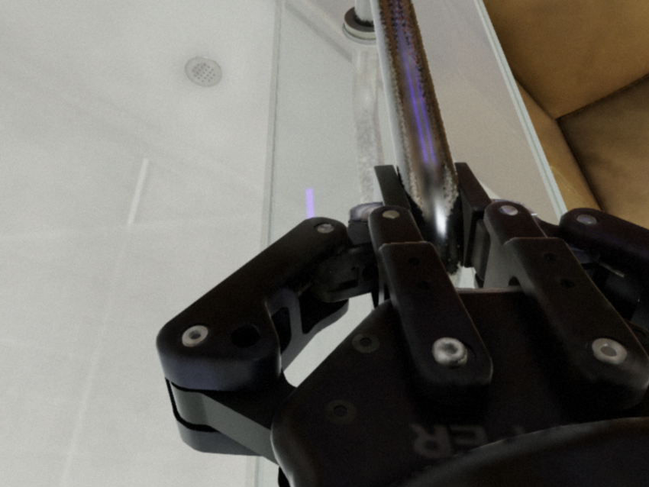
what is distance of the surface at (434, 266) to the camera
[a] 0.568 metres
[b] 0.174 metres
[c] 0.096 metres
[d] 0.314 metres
[c] 0.096 metres
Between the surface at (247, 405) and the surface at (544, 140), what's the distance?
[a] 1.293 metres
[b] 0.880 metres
[b] 0.880 metres
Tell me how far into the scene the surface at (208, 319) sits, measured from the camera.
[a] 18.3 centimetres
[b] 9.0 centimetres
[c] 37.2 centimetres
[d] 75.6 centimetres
[b] 9.0 centimetres
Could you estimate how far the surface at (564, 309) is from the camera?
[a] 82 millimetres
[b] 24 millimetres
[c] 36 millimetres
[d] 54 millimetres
[a] 82 millimetres
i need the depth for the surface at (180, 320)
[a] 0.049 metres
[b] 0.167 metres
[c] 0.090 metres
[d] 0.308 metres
[c] 0.090 metres
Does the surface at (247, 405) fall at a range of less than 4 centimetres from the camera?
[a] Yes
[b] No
[b] No
